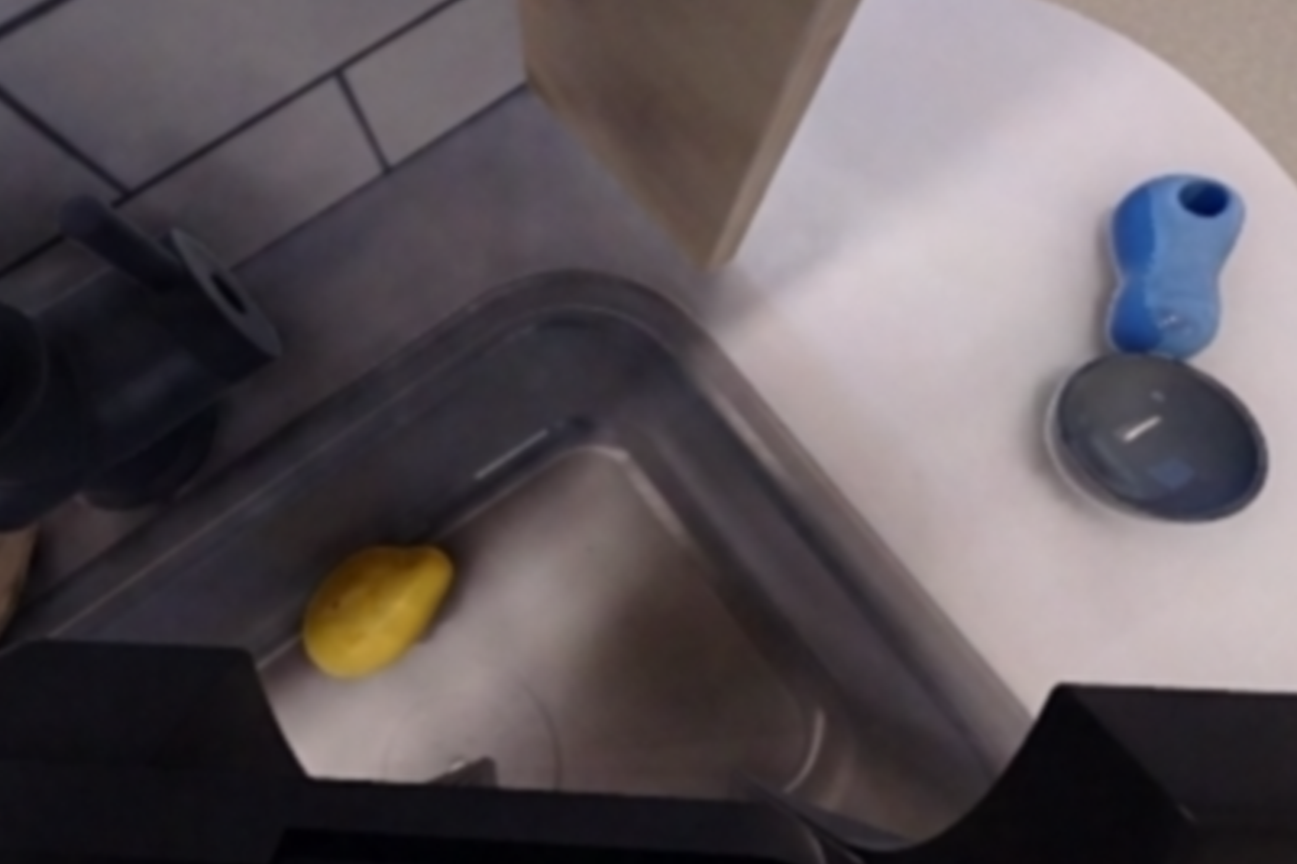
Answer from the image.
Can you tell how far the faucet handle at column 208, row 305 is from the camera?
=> 0.121m
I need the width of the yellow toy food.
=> 0.029m
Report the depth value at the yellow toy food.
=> 0.169m
